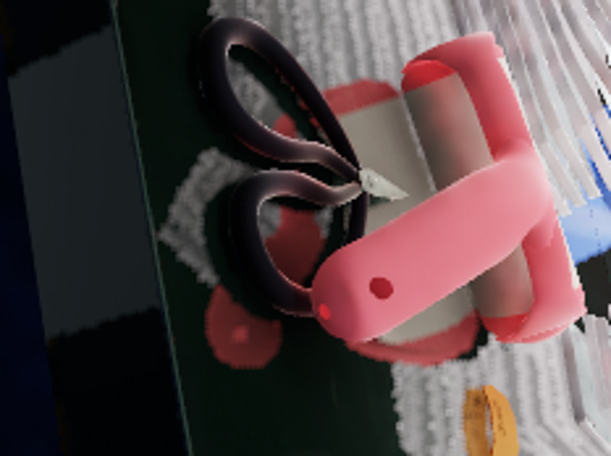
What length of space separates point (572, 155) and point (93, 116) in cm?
27.6

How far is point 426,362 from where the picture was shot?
0.277m

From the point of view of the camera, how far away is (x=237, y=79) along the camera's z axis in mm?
219

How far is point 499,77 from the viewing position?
0.279 m

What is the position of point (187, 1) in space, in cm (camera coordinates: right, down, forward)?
(-3.1, -6.0, 20.8)

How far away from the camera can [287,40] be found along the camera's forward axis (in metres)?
0.253

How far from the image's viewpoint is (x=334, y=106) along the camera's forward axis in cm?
27.0

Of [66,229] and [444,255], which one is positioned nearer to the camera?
[66,229]

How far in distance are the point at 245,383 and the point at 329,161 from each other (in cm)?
8.4

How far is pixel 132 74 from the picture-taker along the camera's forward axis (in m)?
0.179

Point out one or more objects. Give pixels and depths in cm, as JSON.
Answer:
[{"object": "black handled scissors", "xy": [242, 210], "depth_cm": 19.1}, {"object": "pink lint roller", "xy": [468, 79], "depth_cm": 28.1}]

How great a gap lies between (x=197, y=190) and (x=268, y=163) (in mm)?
37

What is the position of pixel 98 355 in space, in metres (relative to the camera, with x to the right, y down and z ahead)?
(-0.045, 0.028, 0.175)

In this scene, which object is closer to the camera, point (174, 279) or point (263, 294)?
point (174, 279)

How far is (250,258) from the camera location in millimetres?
189

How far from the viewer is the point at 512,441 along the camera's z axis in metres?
0.314

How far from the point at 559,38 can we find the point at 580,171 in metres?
0.070
